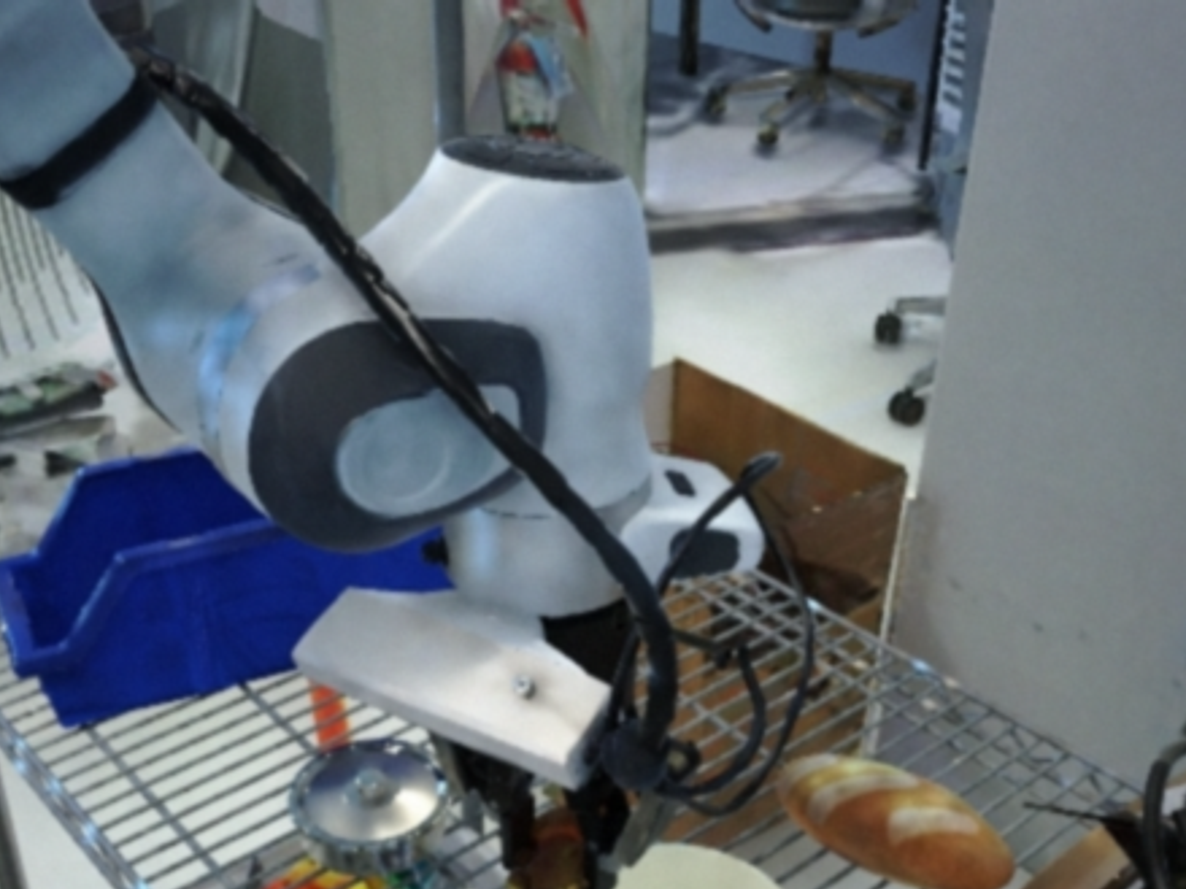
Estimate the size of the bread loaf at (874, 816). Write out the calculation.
Actual size: about 14.1 cm
Edges: (778, 778), (1014, 872)
Size in pixels = sqrt((1014 - 778)^2 + (872 - 778)^2) = 254 px
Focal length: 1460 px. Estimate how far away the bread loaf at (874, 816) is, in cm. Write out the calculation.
Distance = focal length * actual size / size in pixels = 1460 * 14.1 / 254 = 81.0 cm
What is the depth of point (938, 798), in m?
0.818
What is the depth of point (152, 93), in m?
0.524
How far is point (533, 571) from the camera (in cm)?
57.4
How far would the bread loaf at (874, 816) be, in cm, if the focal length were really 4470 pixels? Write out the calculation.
Distance = focal length * actual size / size in pixels = 4470 * 14.1 / 254 = 248.1 cm
